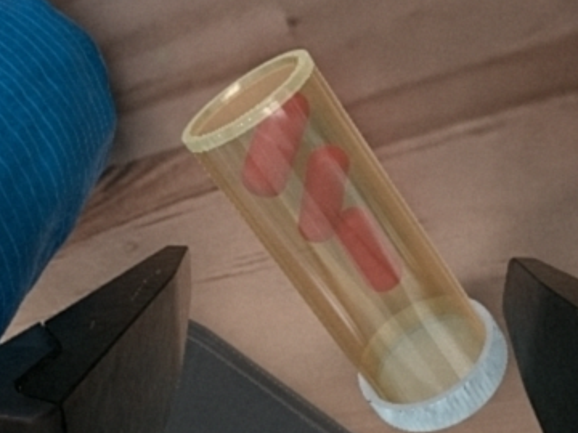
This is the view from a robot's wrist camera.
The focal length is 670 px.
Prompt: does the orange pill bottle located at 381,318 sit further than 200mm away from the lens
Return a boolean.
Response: false

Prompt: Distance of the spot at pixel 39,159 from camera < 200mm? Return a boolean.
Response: true

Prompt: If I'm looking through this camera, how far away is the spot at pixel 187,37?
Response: 106mm

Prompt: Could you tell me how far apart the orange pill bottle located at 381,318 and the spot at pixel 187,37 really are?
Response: 54mm

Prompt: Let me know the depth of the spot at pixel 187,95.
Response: 113mm

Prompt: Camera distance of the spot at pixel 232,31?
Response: 105mm

